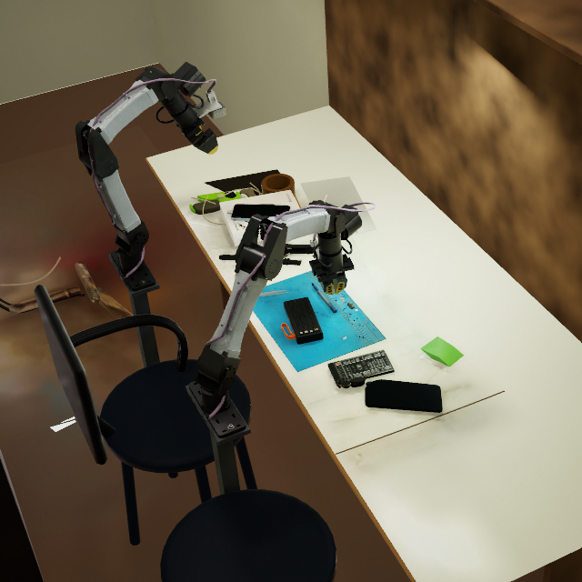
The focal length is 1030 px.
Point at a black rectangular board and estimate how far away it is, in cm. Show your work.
Pixel: (341, 371)
Opposite edges: (331, 375), (389, 360)
Apparent span = sqrt((389 - 331)**2 + (375 - 360)**2) = 60 px
Real span ~ 14.6 cm
Distance = focal length * real span / apparent span = 1030 * 14.6 / 60 = 250.6 cm
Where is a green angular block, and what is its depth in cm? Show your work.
Pixel: (434, 346)
Opposite edges: (429, 342), (455, 362)
Apparent span = sqrt((455 - 429)**2 + (362 - 342)**2) = 33 px
Real span ~ 8.1 cm
Distance = focal length * real span / apparent span = 1030 * 8.1 / 33 = 252.8 cm
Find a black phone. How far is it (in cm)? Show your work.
Pixel: (410, 395)
Opposite edges: (364, 392), (441, 398)
Apparent span = sqrt((441 - 364)**2 + (398 - 392)**2) = 77 px
Real span ~ 17.9 cm
Distance = focal length * real span / apparent span = 1030 * 17.9 / 77 = 239.4 cm
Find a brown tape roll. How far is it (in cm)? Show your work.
Pixel: (271, 186)
Opposite edges: (261, 183), (294, 185)
Apparent span = sqrt((294 - 261)**2 + (185 - 183)**2) = 33 px
Real span ~ 10.2 cm
Distance = focal length * real span / apparent span = 1030 * 10.2 / 33 = 318.4 cm
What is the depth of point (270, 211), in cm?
293.6
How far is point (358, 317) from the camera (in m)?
2.64
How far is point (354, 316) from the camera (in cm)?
264.1
